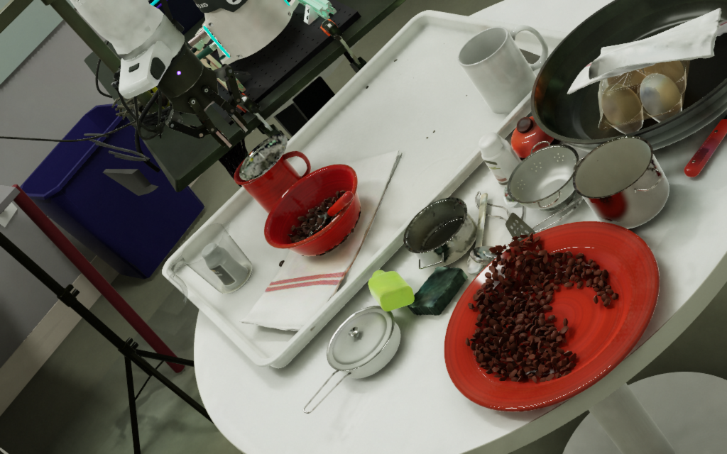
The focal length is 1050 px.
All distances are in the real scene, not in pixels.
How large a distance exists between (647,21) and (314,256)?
569 millimetres

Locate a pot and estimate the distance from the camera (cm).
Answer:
(444, 224), 141.3 cm

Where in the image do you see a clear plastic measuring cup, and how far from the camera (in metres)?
[226, 265], 1.563 metres

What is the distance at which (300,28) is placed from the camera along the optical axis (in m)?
2.00

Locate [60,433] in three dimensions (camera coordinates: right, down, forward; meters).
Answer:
(-0.893, 0.610, 3.107)

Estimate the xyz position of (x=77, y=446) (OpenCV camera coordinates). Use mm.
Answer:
(-815, 626, 3003)

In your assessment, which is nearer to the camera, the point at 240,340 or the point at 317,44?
the point at 240,340

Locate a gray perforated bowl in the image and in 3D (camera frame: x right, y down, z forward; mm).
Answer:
(545, 176), at (231, -64, 1338)

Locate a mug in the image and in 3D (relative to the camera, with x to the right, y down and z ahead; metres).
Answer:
[482, 52], at (0.172, -0.253, 1.526)

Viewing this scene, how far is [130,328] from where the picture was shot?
3.31 m

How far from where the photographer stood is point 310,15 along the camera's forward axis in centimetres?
197.2

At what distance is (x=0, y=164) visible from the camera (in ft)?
10.98

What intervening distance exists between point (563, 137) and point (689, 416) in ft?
2.57

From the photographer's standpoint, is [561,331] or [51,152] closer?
[561,331]

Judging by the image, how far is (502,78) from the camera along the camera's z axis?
4.810ft

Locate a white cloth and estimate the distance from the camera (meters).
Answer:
(663, 45), 1.222 meters

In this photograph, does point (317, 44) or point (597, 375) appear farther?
point (317, 44)

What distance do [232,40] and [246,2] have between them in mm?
80

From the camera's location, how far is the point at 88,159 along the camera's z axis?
3242 millimetres

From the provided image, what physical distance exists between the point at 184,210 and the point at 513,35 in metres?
2.19

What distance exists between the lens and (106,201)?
3298 mm

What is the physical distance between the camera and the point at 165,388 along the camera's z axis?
2.95 meters
